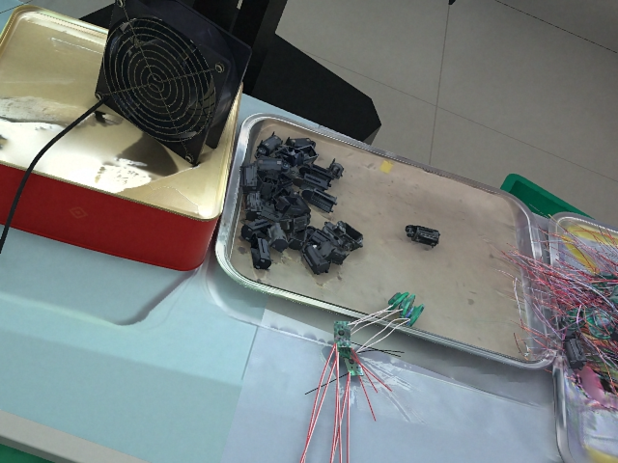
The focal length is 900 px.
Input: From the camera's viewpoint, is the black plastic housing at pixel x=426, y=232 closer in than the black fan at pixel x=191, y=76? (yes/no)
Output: no
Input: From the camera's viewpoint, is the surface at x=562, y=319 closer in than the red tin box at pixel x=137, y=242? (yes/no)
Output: no
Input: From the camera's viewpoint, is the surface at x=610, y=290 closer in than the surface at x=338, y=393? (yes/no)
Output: no
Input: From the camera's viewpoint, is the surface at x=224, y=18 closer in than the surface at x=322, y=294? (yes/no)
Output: no
